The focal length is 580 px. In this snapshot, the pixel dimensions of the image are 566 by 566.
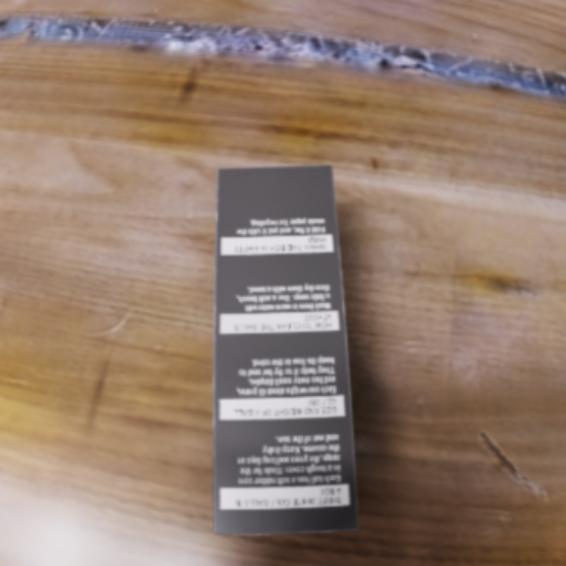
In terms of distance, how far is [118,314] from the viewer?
0.764ft

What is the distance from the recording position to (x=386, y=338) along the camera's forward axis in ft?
0.754

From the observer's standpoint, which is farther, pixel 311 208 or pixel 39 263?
pixel 39 263

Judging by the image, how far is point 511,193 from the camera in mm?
255

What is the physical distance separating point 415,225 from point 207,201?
0.304 feet

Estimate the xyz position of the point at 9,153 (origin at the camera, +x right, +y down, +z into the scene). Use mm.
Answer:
(-138, -62, 263)

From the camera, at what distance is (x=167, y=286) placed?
238 millimetres

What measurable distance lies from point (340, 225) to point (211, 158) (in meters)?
0.068

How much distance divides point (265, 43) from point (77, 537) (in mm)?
254

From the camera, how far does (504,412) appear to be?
0.218 metres

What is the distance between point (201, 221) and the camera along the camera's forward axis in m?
0.249

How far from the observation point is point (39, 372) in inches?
8.76

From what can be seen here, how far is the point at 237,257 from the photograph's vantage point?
197mm

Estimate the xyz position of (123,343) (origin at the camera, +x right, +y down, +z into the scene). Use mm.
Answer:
(-64, 25, 228)

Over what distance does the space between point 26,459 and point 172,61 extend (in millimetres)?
208

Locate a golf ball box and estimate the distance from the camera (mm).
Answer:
[309, 487], 169 mm
